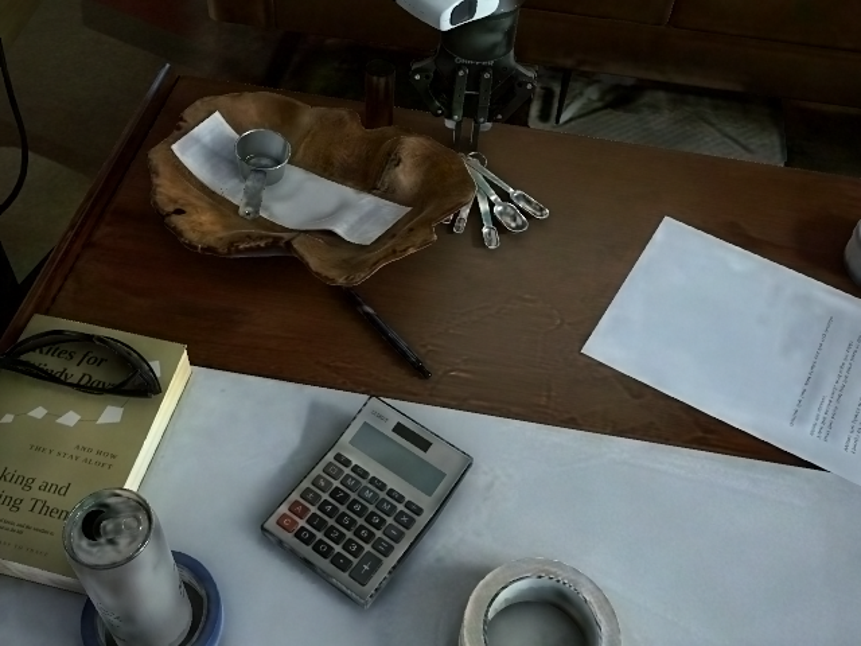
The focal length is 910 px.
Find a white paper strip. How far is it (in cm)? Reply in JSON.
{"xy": [307, 203], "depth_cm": 92.0}
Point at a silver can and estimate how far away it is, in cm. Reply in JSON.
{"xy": [139, 610], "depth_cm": 57.4}
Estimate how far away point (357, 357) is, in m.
0.82
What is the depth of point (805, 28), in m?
1.36
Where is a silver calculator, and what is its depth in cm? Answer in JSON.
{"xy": [347, 541], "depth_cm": 69.2}
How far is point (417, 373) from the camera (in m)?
0.81
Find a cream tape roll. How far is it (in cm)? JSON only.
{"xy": [595, 623], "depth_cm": 63.9}
